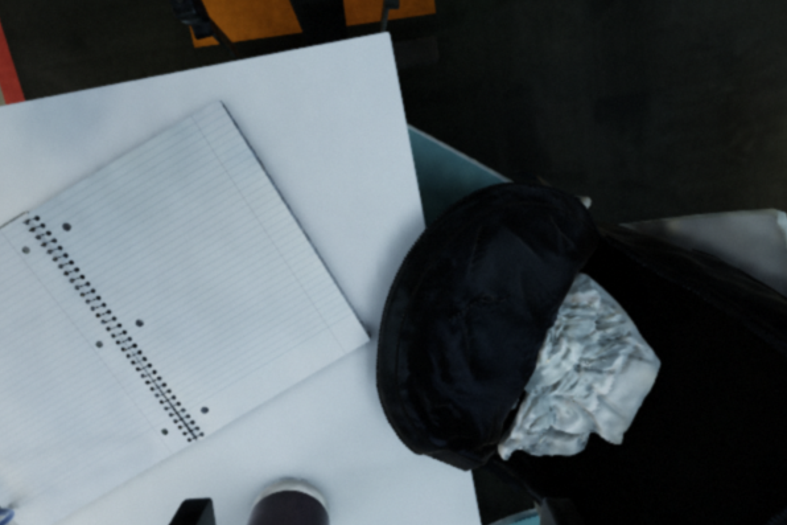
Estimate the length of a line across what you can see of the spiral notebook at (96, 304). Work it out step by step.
Real span ≈ 26.7 cm
Opposite edges: (39, 206), (181, 449)
Span in the image = √((181 − 39)² + (449 − 206)²) = 281 px
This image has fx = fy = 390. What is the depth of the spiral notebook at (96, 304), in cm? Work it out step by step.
Distance from the camera = focal length × real span / span in the image = 390 × 26.7 / 281 = 37.1 cm
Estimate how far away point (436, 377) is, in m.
0.355
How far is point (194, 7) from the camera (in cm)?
35.2
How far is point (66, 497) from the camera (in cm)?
40.0
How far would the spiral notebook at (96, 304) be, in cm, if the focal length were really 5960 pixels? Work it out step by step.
Distance from the camera = focal length × real span / span in the image = 5960 × 26.7 / 281 = 566.3 cm
